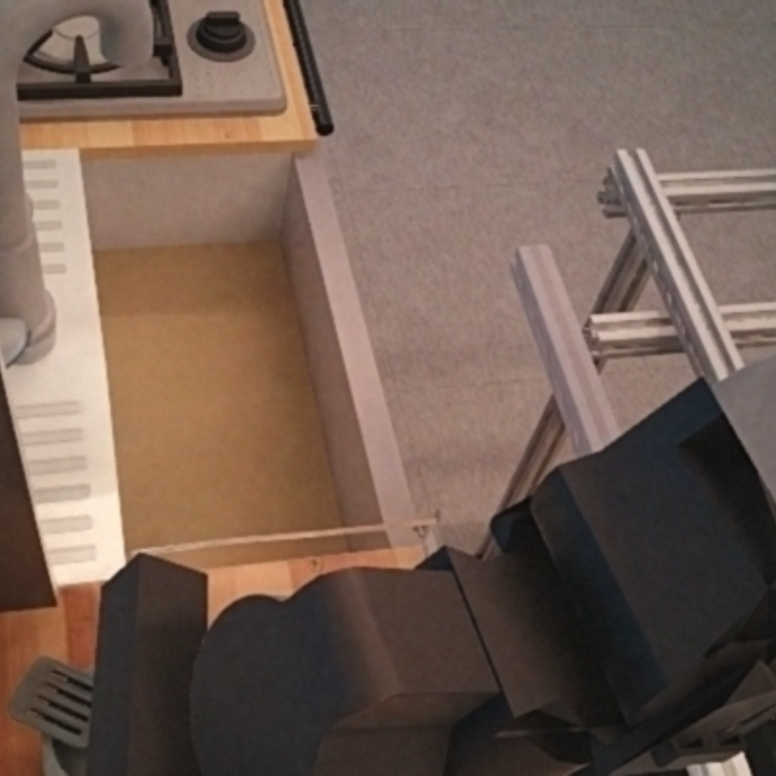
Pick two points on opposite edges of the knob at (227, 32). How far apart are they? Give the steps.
True span ≈ 3.5 cm
Edge pixels: (196, 32), (246, 32)
Span in the image = 246 − 196 = 50 px
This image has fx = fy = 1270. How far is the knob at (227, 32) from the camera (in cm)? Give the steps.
Distance = focal length × true span / span in the image = 1270 × 3.5 / 50 = 88.9 cm
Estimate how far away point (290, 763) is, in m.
0.310
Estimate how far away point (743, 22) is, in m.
1.899
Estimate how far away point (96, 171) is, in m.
0.857
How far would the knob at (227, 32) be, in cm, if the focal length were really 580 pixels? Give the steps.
Distance = focal length × true span / span in the image = 580 × 3.5 / 50 = 40.6 cm
